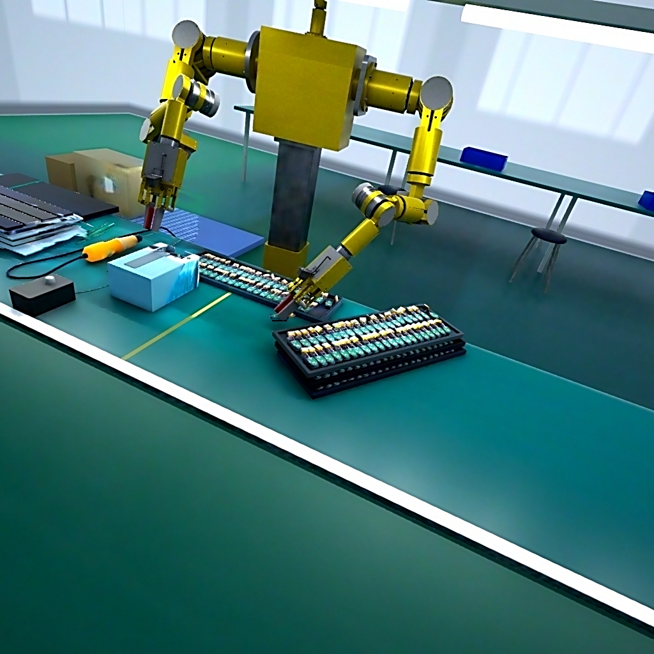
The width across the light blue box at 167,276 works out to 233 mm.
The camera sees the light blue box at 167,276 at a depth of 1037 mm.
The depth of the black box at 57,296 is 967 mm.
